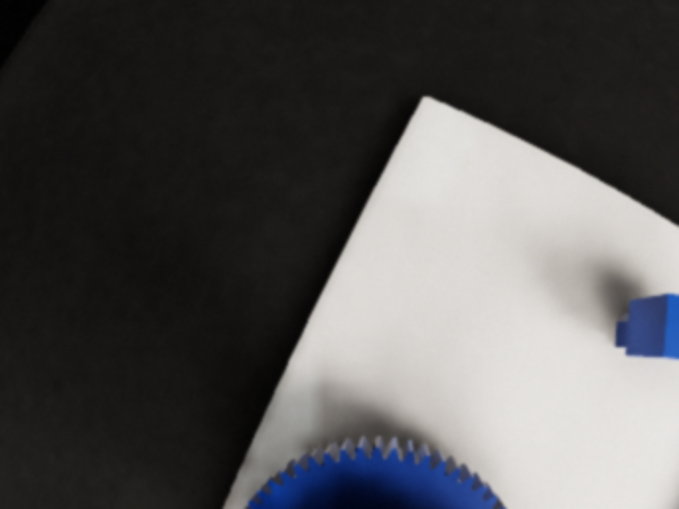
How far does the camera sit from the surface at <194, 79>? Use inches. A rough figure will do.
about 5 inches
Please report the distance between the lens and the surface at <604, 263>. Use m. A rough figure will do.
about 0.10 metres
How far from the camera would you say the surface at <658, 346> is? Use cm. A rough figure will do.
about 7 centimetres
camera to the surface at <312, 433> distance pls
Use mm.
about 101 millimetres
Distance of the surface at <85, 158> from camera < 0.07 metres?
no
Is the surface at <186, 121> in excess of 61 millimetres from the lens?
yes
